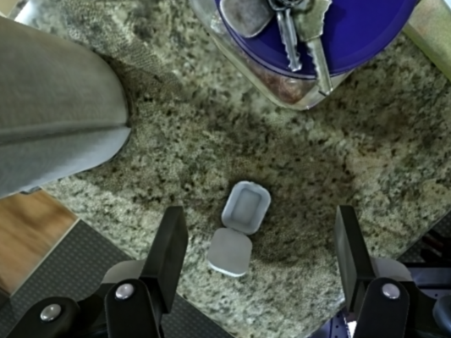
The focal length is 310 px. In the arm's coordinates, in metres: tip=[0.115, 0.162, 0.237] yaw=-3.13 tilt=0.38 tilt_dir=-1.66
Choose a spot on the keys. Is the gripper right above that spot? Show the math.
Keys: pixel (308, 14)
Spot straight below the gripper: (257, 148)
Offset right in the image: about 0.025 m
Offset up in the image: about 0.092 m
Image right, in the arm's axes = (cos(yaw), sin(yaw)) = (cos(-3.13), sin(-3.13)) = (-1.000, -0.012)
Image up, in the arm's axes = (-sin(yaw), cos(yaw)) = (0.012, -1.000)
Move = offset right * image right + offset up * image up = 0.025 * (-1.000, -0.012) + 0.092 * (0.012, -1.000) = (-0.024, -0.092) m
Goal = tip + move = (0.115, 0.162) + (-0.024, -0.092) = (0.091, 0.070) m
Length of the move = sqrt((-0.024)^2 + (-0.092)^2) = 0.095 m
Lined up (within 0.02 m)? 0.095 >= 0.02, so no
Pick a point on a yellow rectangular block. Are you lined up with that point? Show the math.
Yellow rectangular block: pixel (432, 13)
Spot straight below the gripper: (257, 148)
Offset right in the image: about 0.174 m
Offset up in the image: about 0.135 m
Image right, in the arm's axes = (cos(yaw), sin(yaw)) = (cos(-3.13), sin(-3.13)) = (-1.000, -0.012)
Image up, in the arm's axes = (-sin(yaw), cos(yaw)) = (0.012, -1.000)
Move = offset right * image right + offset up * image up = 0.174 * (-1.000, -0.012) + 0.135 * (0.012, -1.000) = (-0.172, -0.137) m
Goal = tip + move = (0.115, 0.162) + (-0.172, -0.137) = (-0.057, 0.025) m
Length of the move = sqrt((-0.172)^2 + (-0.137)^2) = 0.220 m
Lined up (within 0.02 m)? 0.220 >= 0.02, so no
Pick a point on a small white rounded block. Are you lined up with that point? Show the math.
Small white rounded block: pixel (240, 201)
Spot straight below the gripper: (257, 148)
Offset right in the image: about -0.020 m
Offset up in the image: about -0.061 m
Image right, in the arm's axes = (cos(yaw), sin(yaw)) = (cos(-3.13), sin(-3.13)) = (-1.000, -0.012)
Image up, in the arm's axes = (-sin(yaw), cos(yaw)) = (0.012, -1.000)
Move = offset right * image right + offset up * image up = -0.020 * (-1.000, -0.012) + (-0.061) * (0.012, -1.000) = (0.019, 0.061) m
Goal = tip + move = (0.115, 0.162) + (0.019, 0.061) = (0.134, 0.223) m
Length of the move = sqrt(0.019^2 + 0.061^2) = 0.064 m
Lined up (within 0.02 m)? 0.064 >= 0.02, so no
